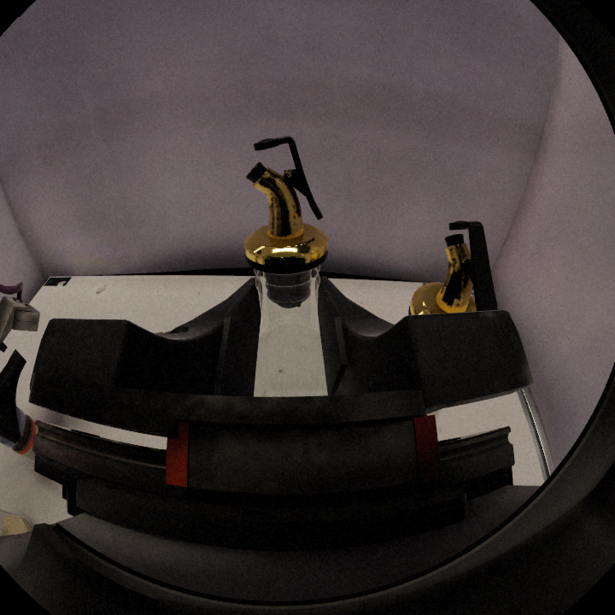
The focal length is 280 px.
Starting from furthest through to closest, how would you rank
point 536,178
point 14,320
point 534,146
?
point 536,178 > point 534,146 > point 14,320

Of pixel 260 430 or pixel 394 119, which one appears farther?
pixel 394 119

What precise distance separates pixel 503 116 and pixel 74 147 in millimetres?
792

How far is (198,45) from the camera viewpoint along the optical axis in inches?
10.23

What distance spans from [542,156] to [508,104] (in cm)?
12.0

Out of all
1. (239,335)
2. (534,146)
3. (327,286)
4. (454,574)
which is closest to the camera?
(454,574)

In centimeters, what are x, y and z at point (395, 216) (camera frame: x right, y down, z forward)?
(16.4, -16.7, 47.9)

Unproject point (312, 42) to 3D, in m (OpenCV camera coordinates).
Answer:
(0.007, -0.374, 0.267)

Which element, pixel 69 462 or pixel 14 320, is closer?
pixel 69 462

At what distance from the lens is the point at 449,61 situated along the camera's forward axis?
0.26 meters

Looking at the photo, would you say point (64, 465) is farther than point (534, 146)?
No

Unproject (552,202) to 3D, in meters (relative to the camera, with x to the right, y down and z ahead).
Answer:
(0.432, -0.182, 0.332)

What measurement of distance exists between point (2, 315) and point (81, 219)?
15.21 inches

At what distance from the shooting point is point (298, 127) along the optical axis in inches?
14.65

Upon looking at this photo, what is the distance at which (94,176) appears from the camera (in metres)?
0.40

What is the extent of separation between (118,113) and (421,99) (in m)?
0.51

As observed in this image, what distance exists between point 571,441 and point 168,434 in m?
0.55

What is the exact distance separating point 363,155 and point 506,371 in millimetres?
453

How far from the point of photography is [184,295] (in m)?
0.51

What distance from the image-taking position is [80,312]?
1.549ft

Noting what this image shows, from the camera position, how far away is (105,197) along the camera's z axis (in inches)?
17.29

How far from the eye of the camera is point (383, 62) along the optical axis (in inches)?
11.14

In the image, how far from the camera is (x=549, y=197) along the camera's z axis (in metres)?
0.34
